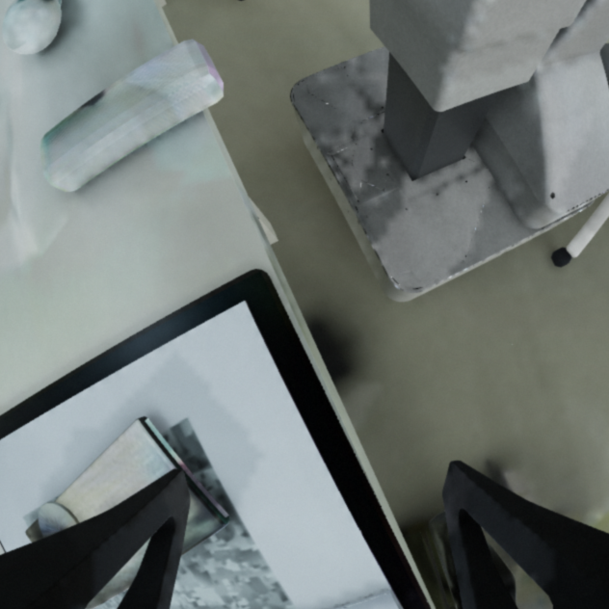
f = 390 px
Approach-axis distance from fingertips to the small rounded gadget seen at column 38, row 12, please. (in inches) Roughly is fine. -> approximately 7 inches
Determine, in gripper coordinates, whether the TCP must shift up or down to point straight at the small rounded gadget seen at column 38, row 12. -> up
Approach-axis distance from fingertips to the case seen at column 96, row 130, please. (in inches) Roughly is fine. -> approximately 5 inches
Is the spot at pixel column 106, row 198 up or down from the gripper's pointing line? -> up
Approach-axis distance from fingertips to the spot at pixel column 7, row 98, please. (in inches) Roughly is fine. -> approximately 8 inches
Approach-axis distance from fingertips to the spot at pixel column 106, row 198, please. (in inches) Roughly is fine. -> approximately 6 inches
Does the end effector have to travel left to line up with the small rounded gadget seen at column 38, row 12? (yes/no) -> yes
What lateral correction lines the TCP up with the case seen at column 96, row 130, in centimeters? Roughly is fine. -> left: 13 centimeters
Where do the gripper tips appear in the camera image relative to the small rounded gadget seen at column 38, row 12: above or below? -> below
